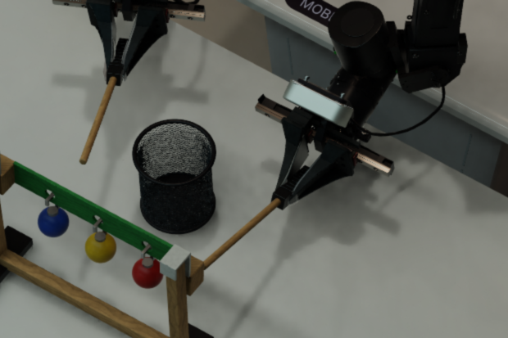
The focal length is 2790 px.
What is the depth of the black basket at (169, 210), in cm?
313.0
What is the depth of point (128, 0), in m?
3.083
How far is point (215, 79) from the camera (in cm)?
321.3
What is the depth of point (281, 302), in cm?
304.3
